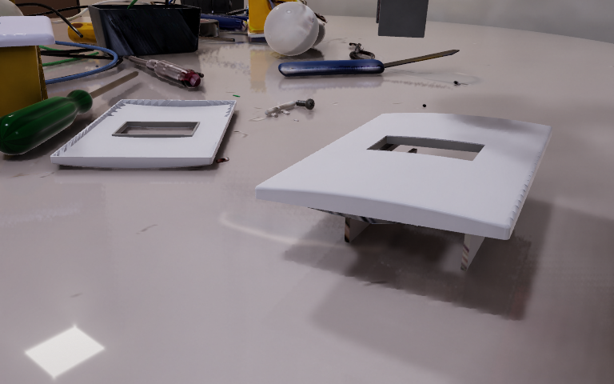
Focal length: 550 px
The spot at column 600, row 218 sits 228 mm from the camera.
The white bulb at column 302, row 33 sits 568 mm from the camera.
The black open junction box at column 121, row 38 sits 569 mm from the camera.
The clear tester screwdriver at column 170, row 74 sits 456 mm from the camera.
